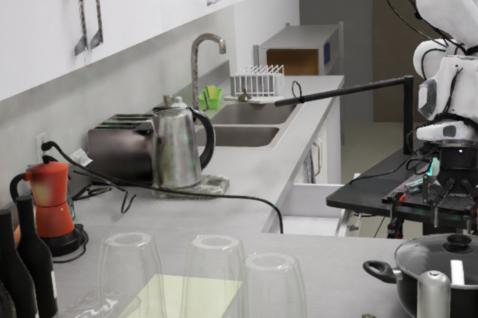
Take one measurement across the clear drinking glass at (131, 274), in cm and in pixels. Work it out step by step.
Actual span ≈ 11.9 cm
Endpoints: (98, 274), (163, 274)
Span in pixels = 163 - 98 = 65 px
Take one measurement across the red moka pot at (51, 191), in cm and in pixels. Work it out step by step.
Actual span ≈ 18.4 cm
Endpoints: (37, 164), (45, 237)
Span in pixels = sqrt((45 - 37)^2 + (237 - 164)^2) = 73 px
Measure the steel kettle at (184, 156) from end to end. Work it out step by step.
Actual span ≈ 24.0 cm
Endpoints: (181, 108), (187, 188)
Span in pixels = sqrt((187 - 181)^2 + (188 - 108)^2) = 80 px
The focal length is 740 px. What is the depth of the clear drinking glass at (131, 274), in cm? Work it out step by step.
Distance from the camera = focal length * actual span / span in pixels = 740 * 11.9 / 65 = 135.5 cm
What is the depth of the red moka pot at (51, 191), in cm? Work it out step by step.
Distance from the camera = focal length * actual span / span in pixels = 740 * 18.4 / 73 = 186.5 cm
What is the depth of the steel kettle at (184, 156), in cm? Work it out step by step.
Distance from the camera = focal length * actual span / span in pixels = 740 * 24.0 / 80 = 222.0 cm
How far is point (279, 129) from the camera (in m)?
2.930
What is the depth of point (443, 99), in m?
1.458
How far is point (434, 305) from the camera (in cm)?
113.8
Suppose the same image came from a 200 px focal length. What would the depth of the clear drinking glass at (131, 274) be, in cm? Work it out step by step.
Distance from the camera = focal length * actual span / span in pixels = 200 * 11.9 / 65 = 36.6 cm
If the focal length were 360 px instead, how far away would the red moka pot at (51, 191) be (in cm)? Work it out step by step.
Distance from the camera = focal length * actual span / span in pixels = 360 * 18.4 / 73 = 90.7 cm
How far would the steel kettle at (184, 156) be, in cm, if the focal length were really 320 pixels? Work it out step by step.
Distance from the camera = focal length * actual span / span in pixels = 320 * 24.0 / 80 = 96.0 cm
